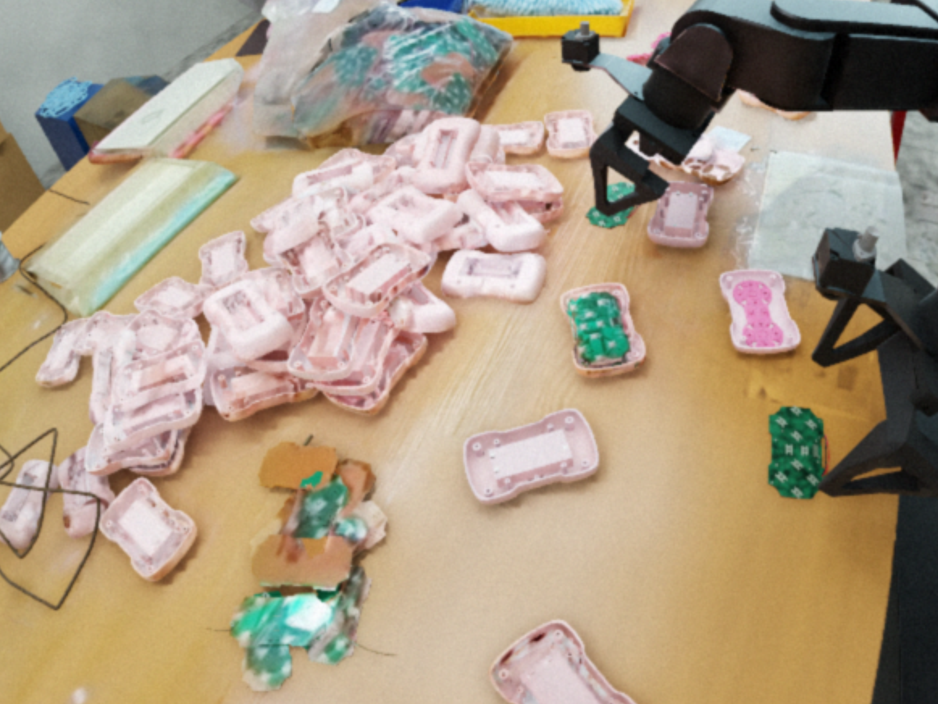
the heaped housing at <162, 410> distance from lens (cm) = 49.2
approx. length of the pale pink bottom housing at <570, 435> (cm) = 8.9
